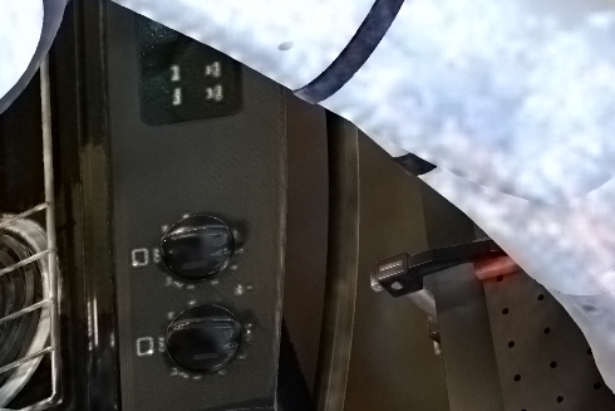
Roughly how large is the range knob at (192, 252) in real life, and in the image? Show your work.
Actual size ≈ 5.5 cm
Endpoints: (172, 273), (223, 222)
Size in the image = √((223 − 172)² + (273 − 222)²) = 72 px
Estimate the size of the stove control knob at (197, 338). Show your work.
Actual size ≈ 5.4 cm
Endpoints: (165, 338), (242, 338)
Size in the image = 242 − 165 = 77 px
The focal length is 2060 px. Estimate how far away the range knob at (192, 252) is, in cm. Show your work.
Depth = focal length × actual size / size in the image = 2060 × 5.5 / 72 = 157.4 cm
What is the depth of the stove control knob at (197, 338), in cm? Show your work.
Depth = focal length × actual size / size in the image = 2060 × 5.4 / 77 = 144.5 cm
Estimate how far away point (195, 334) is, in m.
1.453
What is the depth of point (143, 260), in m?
1.516
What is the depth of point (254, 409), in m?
1.431
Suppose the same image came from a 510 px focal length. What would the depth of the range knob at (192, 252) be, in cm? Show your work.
Depth = focal length × actual size / size in the image = 510 × 5.5 / 72 = 39.0 cm
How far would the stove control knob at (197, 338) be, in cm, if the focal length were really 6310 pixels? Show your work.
Depth = focal length × actual size / size in the image = 6310 × 5.4 / 77 = 442.5 cm
